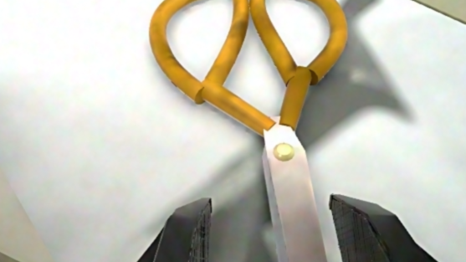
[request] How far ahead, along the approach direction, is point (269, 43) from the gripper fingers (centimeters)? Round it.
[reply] About 9 centimeters, forward only.
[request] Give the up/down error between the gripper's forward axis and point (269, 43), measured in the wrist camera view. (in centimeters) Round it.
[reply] 3 centimeters up.
